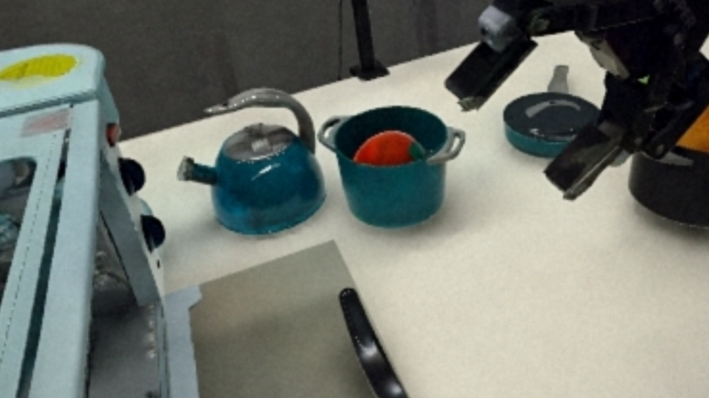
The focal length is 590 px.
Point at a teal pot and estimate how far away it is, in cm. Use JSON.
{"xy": [385, 206], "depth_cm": 56.9}
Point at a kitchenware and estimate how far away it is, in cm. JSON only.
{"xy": [252, 143], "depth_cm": 59.3}
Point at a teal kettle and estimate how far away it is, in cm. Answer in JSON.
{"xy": [235, 202], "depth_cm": 59.1}
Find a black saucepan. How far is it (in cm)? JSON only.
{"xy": [679, 199], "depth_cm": 52.3}
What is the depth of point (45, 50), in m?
0.518
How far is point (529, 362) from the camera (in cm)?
45.0
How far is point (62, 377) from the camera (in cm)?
23.1
